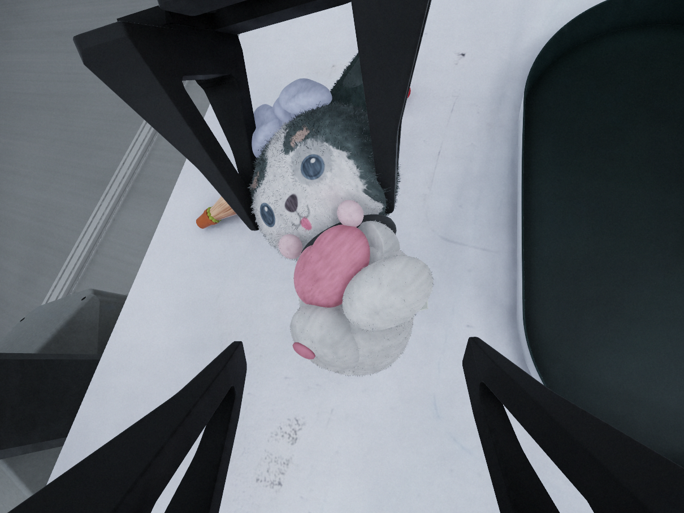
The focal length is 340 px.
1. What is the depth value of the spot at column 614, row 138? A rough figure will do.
about 0.23 metres
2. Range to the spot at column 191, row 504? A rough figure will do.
about 0.10 metres
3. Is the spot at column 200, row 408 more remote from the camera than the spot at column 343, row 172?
no
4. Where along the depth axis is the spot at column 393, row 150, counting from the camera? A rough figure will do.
about 0.11 metres
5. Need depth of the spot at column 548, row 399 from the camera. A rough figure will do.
about 0.08 metres
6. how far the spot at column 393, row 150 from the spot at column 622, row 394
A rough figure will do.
about 0.20 metres
